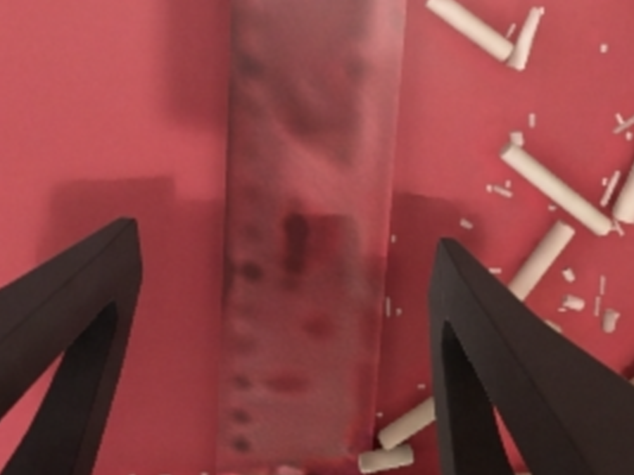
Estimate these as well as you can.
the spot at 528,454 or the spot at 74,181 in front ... The spot at 528,454.
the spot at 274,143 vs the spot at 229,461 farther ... The spot at 229,461.
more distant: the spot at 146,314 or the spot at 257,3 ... The spot at 146,314.
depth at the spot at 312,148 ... 14.9 cm.
